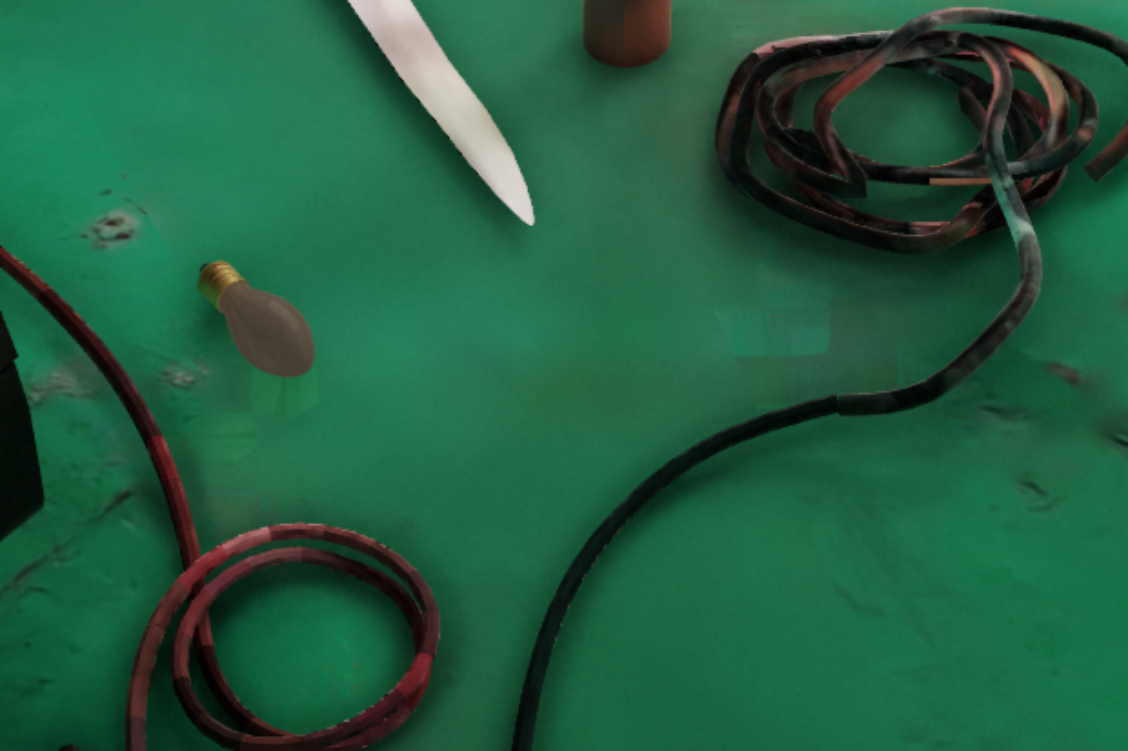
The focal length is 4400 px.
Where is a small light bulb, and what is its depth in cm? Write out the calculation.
Location: (284, 350)
Edge pixels: (233, 340), (277, 296)
Size in pixels = sqrt((277 - 233)**2 + (340 - 296)**2) = 62 px
True size ~ 1.8 cm
Depth = focal length * true size / size in pixels = 4400 * 1.8 / 62 = 127.7 cm
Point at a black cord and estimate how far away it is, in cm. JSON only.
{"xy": [535, 670], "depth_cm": 118.1}
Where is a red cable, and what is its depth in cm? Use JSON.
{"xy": [424, 651], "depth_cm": 117.8}
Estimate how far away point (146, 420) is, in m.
1.239
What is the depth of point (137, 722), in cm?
117.0
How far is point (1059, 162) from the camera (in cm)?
130.5
